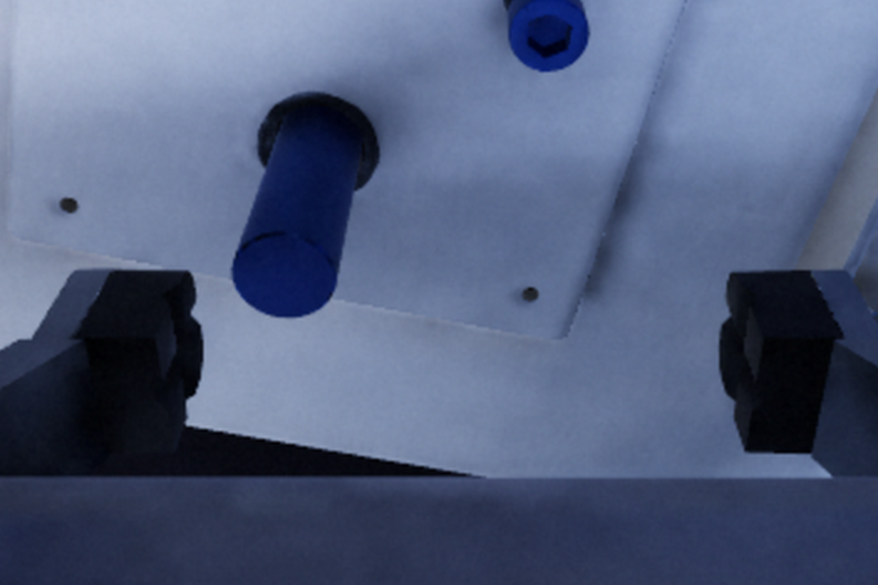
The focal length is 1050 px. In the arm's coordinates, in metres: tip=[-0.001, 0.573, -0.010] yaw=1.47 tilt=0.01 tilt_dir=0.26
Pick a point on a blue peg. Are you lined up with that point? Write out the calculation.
Blue peg: at (303, 263)
Spot straight below the gripper: (462, 128)
Error right in the picture ~ -0.023 m
Error up in the picture ~ -0.001 m
Picture right, in the arm's axes = (cos(yaw), sin(yaw)) = (cos(1.47), sin(1.47)) = (0.101, 0.995)
Picture up, in the arm's axes = (-sin(yaw), cos(yaw)) = (-0.995, 0.101)
Move = error right * picture right + error up * picture up = -0.023 * (0.101, 0.995) + (-0.001) * (-0.995, 0.101) = (-0.001, -0.023) m
New position = tip + move = (-0.001, 0.573) + (-0.001, -0.023) = (-0.002, 0.550) m
Length of the move = sqrt((-0.001)**2 + (-0.023)**2) = 0.023 m
Lined up (within 0.02 m)? 0.023 >= 0.02, so no
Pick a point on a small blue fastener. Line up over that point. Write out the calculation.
Small blue fastener: at (556, 33)
Spot straight below the gripper: (462, 128)
Error right in the picture ~ 0.016 m
Error up in the picture ~ 0.024 m
Picture right, in the arm's axes = (cos(yaw), sin(yaw)) = (cos(1.47), sin(1.47)) = (0.101, 0.995)
Picture up, in the arm's axes = (-sin(yaw), cos(yaw)) = (-0.995, 0.101)
Move = error right * picture right + error up * picture up = 0.016 * (0.101, 0.995) + 0.024 * (-0.995, 0.101) = (-0.022, 0.018) m
New position = tip + move = (-0.001, 0.573) + (-0.022, 0.018) = (-0.023, 0.591) m
Length of the move = sqrt((-0.022)**2 + 0.018**2) = 0.028 m
Lined up to begin with (within 0.02 m)? 0.028 >= 0.02, so no
